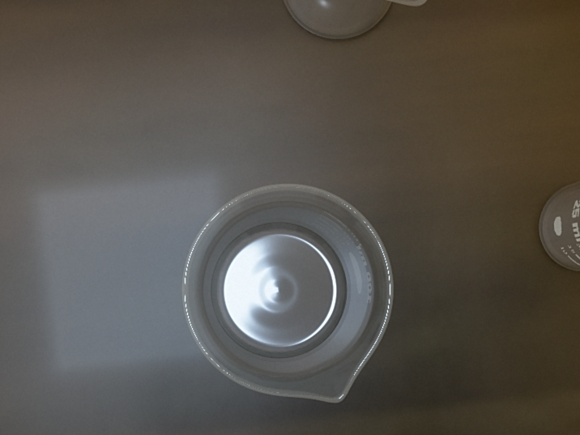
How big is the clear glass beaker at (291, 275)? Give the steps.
Physical span ~ 6.0 cm
Edges: (253, 390), (321, 188)
Span in the image = sqrt((321 - 253)**2 + (390 - 188)**2) = 213 px
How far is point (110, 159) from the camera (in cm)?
31.1
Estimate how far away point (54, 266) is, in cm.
31.2
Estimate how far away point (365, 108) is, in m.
0.31
